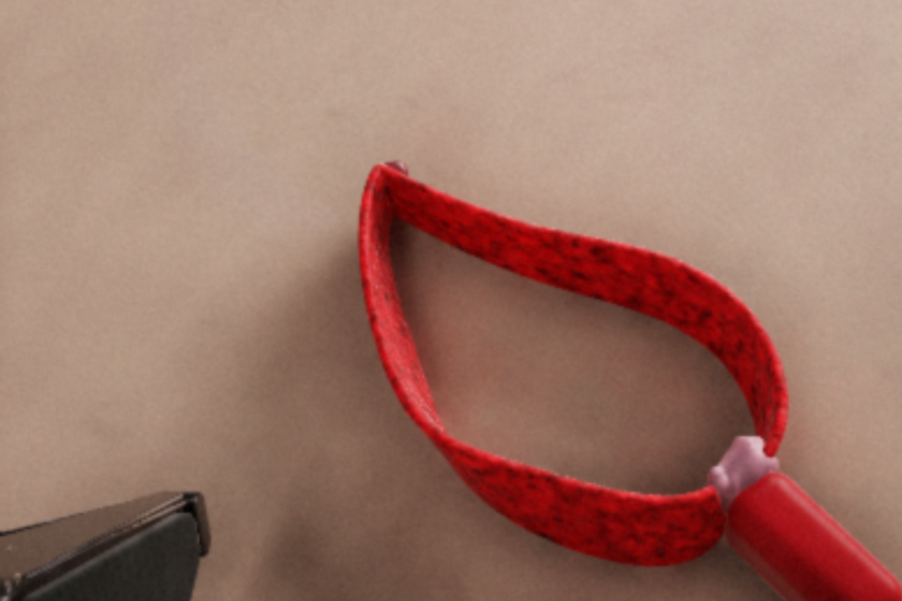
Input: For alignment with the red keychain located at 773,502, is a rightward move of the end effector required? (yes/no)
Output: yes
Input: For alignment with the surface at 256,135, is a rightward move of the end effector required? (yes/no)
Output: no
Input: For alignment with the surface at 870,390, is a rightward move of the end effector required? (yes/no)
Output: yes
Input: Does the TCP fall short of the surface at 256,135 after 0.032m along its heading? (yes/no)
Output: yes
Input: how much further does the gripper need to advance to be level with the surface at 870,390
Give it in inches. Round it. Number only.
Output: 1
